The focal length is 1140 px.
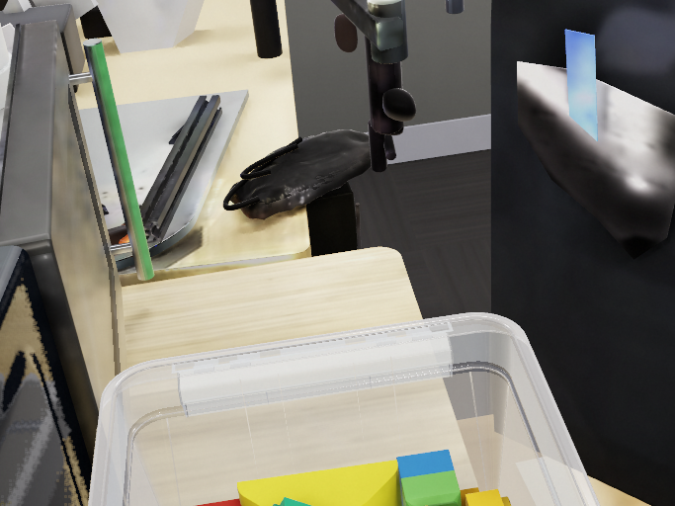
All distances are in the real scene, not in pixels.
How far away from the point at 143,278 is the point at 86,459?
348 millimetres

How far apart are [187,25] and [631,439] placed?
1143 millimetres

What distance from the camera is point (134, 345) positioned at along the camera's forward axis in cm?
93.0

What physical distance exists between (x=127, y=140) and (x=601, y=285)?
841 mm

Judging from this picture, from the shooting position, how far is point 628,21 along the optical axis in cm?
55.6

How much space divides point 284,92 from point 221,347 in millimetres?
617

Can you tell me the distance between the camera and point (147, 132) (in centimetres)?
136.6

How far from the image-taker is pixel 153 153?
51.83 inches

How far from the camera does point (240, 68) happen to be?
1.542 meters

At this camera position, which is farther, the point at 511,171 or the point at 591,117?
the point at 511,171

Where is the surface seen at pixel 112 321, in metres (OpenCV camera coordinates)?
(-0.169, 0.052, 0.855)

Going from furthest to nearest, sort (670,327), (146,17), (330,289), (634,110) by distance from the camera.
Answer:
(146,17), (330,289), (670,327), (634,110)

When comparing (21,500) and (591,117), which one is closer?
(21,500)

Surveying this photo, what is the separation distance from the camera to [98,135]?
54.01 inches

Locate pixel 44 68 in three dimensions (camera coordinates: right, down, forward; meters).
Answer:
(-0.196, -0.124, 0.775)

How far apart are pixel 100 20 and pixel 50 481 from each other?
1.227 m

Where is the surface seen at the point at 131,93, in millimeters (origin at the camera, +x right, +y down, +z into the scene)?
(-268, -208, 1505)

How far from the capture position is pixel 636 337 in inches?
24.37

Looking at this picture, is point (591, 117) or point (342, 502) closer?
point (591, 117)

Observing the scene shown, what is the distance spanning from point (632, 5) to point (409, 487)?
0.293 metres

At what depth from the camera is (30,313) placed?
21.81 inches

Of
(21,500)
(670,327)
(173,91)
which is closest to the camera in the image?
(21,500)

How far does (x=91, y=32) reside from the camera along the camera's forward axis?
1.683 meters
